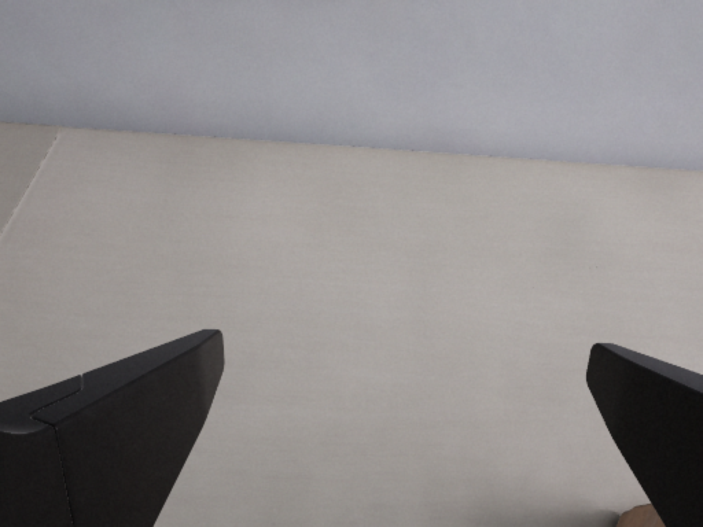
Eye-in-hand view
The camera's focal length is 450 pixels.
lens-to-point at (209, 172) distance = 52.1cm.
depth at the point at (569, 66) = 45.8cm.
distance between the point at (291, 52) and the point at (258, 492) = 40.4cm.
depth of the point at (291, 52) = 45.6cm.
measured depth of the point at (235, 221) = 48.4cm.
measured distance the point at (569, 66) to the point at (209, 172) = 40.2cm.
closer to viewer the point at (512, 321) vs the point at (258, 492) = The point at (258, 492).
